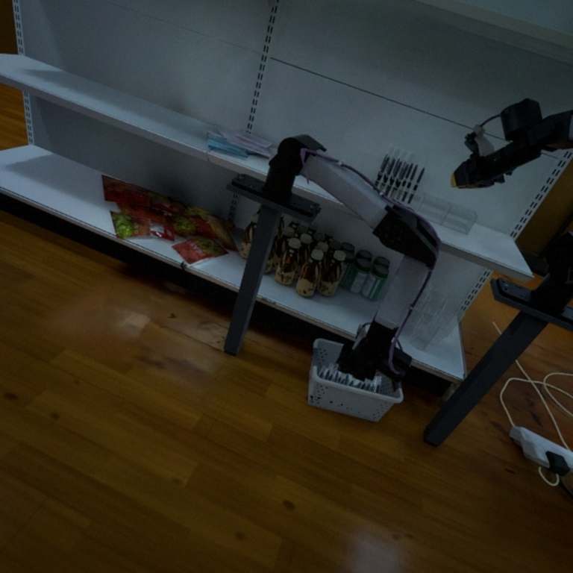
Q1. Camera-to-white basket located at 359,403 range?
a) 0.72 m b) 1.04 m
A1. b) 1.04 m

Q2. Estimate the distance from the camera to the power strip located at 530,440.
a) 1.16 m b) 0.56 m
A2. a) 1.16 m

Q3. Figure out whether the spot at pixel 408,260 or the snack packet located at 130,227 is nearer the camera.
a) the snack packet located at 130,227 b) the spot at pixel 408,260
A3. b) the spot at pixel 408,260

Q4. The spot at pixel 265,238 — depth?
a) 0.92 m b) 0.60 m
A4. a) 0.92 m

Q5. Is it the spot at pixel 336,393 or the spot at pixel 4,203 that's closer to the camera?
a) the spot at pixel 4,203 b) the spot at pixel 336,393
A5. b) the spot at pixel 336,393

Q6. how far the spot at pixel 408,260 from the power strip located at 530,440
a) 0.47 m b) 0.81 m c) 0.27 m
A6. b) 0.81 m

